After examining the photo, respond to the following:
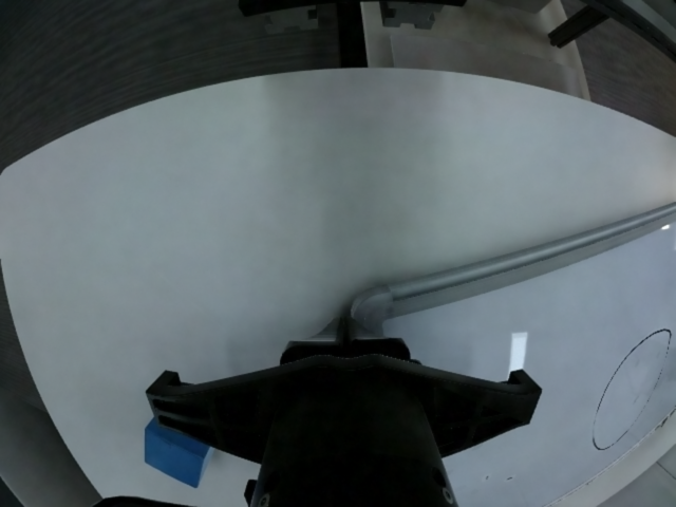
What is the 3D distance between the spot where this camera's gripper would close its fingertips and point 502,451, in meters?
0.19

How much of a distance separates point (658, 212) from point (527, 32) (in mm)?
478

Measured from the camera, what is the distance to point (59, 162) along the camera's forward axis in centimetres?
16.8

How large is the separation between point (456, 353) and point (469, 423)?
0.09m

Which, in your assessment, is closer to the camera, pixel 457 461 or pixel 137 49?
pixel 457 461

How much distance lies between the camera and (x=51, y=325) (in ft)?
0.63

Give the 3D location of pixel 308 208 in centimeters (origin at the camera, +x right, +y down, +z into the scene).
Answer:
(-1.8, -2.8, 17.8)

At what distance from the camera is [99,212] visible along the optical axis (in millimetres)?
176

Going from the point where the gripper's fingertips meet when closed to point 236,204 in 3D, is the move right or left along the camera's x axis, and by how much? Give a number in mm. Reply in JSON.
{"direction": "left", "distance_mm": 68}

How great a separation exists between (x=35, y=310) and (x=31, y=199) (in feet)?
0.39

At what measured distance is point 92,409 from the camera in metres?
0.21

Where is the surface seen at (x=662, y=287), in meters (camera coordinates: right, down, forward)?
(0.349, 0.037, 0.171)

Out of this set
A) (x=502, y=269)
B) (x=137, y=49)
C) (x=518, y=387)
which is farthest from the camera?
(x=137, y=49)

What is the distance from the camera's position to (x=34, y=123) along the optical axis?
828 millimetres

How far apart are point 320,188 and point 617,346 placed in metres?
0.31

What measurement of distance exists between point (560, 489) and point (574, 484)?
0.03m

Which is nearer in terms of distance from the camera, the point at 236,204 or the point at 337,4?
the point at 236,204

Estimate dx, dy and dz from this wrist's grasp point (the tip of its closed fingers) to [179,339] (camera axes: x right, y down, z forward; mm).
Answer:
(-123, 13, 7)

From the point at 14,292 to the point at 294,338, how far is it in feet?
1.15

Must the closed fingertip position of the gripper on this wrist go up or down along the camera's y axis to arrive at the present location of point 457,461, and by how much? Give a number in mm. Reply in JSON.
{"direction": "down", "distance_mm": 128}

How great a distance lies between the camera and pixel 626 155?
168 mm

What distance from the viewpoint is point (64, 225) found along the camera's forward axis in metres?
0.18

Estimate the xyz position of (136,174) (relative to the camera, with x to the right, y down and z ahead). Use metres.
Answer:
(-0.147, -0.057, 0.173)

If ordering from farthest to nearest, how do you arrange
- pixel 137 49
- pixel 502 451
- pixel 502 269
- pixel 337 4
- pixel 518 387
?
1. pixel 137 49
2. pixel 337 4
3. pixel 502 451
4. pixel 502 269
5. pixel 518 387

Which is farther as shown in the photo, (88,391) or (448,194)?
(88,391)

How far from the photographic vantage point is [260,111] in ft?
0.55

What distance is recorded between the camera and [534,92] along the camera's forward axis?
16.3cm
